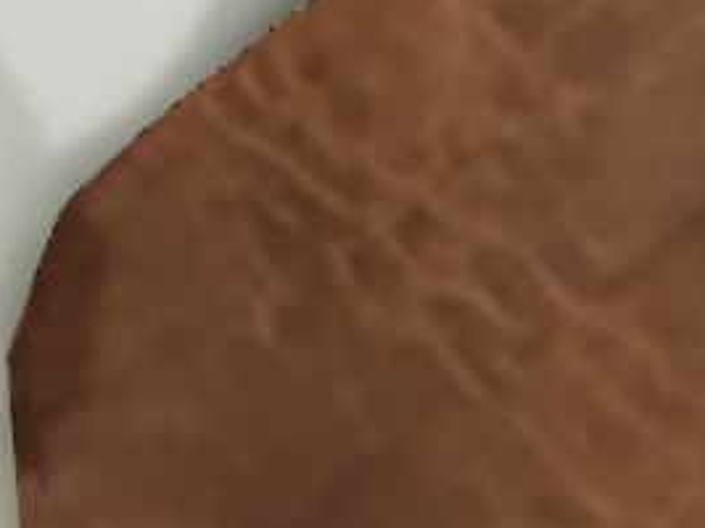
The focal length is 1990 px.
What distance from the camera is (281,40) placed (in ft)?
0.538

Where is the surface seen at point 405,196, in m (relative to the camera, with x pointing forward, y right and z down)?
(0.169, 0.004, -0.006)

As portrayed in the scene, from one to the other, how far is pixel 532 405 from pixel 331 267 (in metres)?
0.022

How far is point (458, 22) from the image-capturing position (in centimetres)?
16.2

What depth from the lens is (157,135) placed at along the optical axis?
16.9cm

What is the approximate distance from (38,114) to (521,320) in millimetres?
46

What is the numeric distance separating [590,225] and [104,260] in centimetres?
4.2

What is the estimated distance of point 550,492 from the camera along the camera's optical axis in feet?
0.587

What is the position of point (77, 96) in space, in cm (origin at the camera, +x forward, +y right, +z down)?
(17.0, -2.3, -1.4)

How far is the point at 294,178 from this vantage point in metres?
0.170

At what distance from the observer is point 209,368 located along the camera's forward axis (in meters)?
0.177

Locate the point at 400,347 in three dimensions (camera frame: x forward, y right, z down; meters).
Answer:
(0.176, 0.004, 0.007)

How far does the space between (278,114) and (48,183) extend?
2.2 cm

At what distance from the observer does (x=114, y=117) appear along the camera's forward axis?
171mm

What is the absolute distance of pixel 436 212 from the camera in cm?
17.0

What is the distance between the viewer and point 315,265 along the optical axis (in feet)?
0.569
